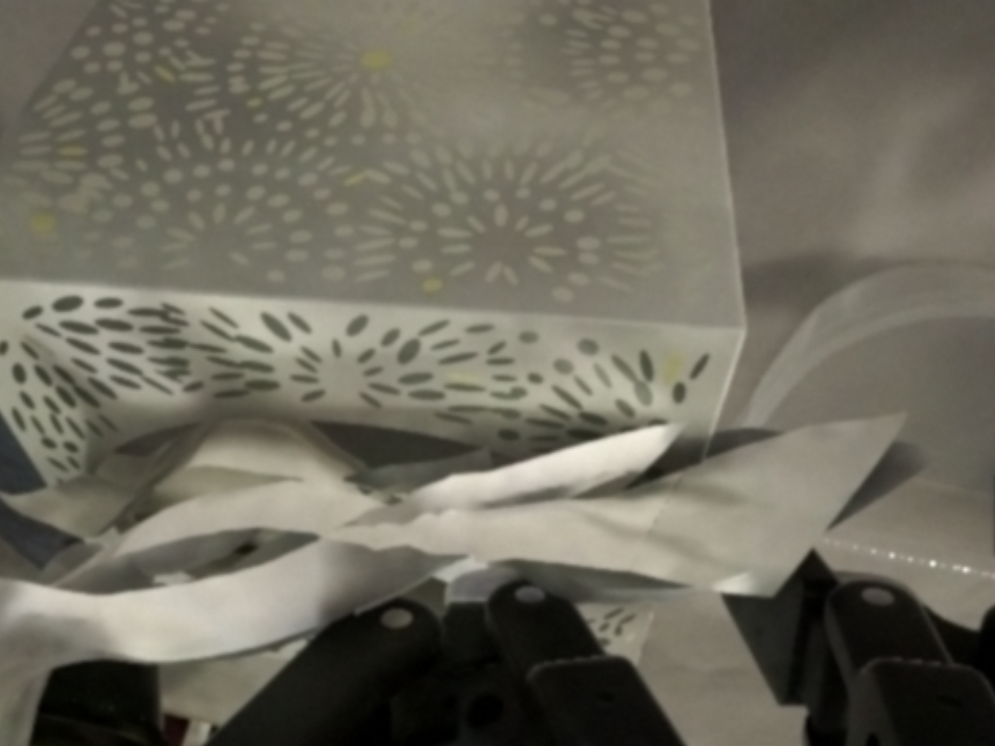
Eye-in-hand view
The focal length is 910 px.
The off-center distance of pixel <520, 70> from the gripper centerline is 0.9 inches left.
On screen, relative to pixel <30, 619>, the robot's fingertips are higher.
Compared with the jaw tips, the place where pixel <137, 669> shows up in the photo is lower.
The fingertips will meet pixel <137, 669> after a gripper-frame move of 7.9 inches left, 7.9 inches down and 9.6 inches forward.
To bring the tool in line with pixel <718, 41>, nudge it right.
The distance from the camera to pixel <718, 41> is 8.3 inches.
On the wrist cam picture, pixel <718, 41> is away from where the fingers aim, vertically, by 3.5 inches up.
